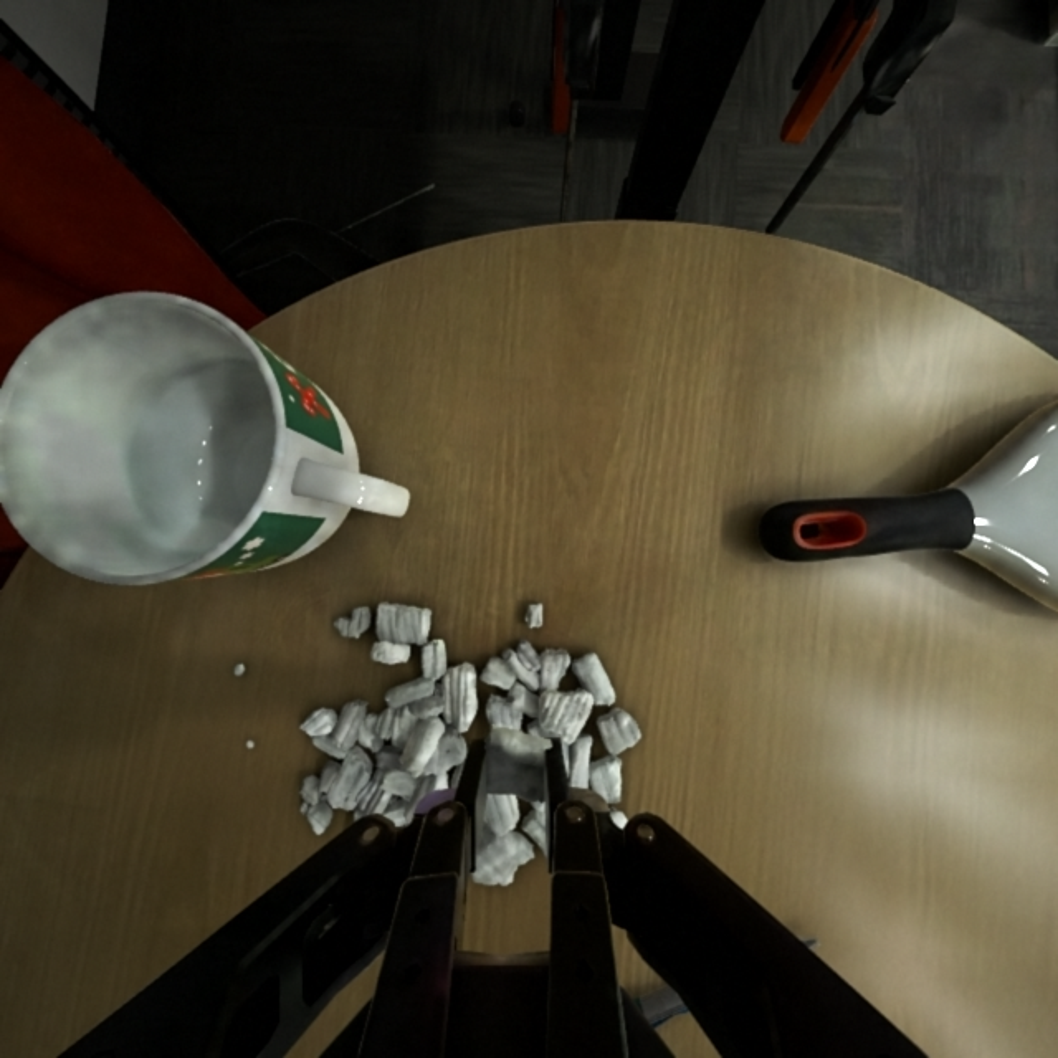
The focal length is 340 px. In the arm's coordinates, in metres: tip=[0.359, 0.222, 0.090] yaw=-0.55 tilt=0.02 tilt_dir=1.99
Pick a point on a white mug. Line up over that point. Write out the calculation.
White mug: pixel (108, 419)
Where the gripper would land: (521, 689)
Error right in the image ≈ -0.203 m
Error up in the image ≈ 0.152 m
Image right, in the arm's axes = (cos(yaw), sin(yaw)) = (cos(-0.55), sin(-0.55)) = (0.853, -0.523)
Image up, in the arm's axes = (-sin(yaw), cos(yaw)) = (0.523, 0.853)
Move = error right × image right + error up × image up = -0.203 × (0.853, -0.523) + 0.152 × (0.523, 0.853) = (-0.094, 0.236) m
Goal = tip + move = (0.359, 0.222) + (-0.094, 0.236) = (0.265, 0.458) m
Length of the move = √((-0.094)² + 0.236²) = 0.254 m
Lined up before moving (within 0.02 m)? 0.254 ≥ 0.02, so no
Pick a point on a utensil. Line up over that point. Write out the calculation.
Utensil: pixel (1019, 511)
Where the gripper would land: (521, 689)
Error right in the image ≈ 0.274 m
Error up in the image ≈ 0.107 m
Image right, in the arm's axes = (cos(yaw), sin(yaw)) = (cos(-0.55), sin(-0.55)) = (0.853, -0.523)
Image up, in the arm's axes = (-sin(yaw), cos(yaw)) = (0.523, 0.853)
Move = error right × image right + error up × image up = 0.274 × (0.853, -0.523) + 0.107 × (0.523, 0.853) = (0.290, -0.052) m
Goal = tip + move = (0.359, 0.222) + (0.290, -0.052) = (0.649, 0.170) m
Length of the move = √(0.290² + (-0.052)²) = 0.295 m
Lined up before moving (within 0.02 m)? 0.295 ≥ 0.02, so no
